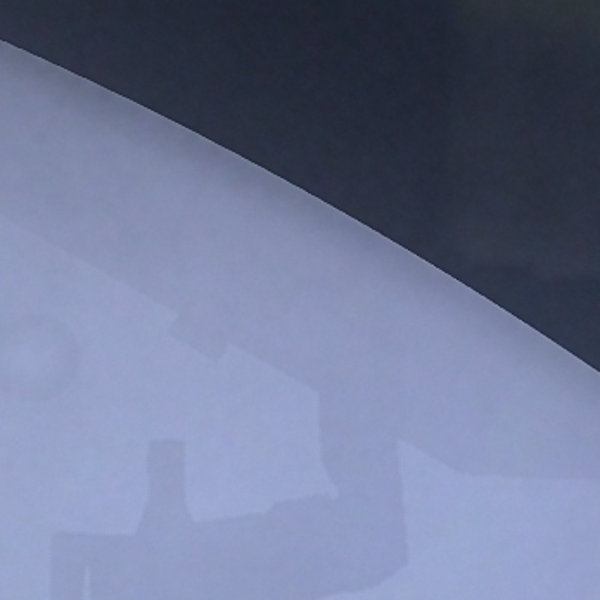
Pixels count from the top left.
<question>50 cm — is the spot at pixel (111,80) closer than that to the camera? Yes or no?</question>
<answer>Yes.</answer>
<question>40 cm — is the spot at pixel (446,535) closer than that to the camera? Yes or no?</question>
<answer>Yes.</answer>
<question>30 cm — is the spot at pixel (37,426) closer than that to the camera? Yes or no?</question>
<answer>Yes.</answer>
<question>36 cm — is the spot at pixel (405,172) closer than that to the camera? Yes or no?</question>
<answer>Yes.</answer>
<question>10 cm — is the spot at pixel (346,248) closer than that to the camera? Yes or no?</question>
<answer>No.</answer>
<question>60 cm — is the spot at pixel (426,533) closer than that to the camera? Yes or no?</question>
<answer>Yes.</answer>
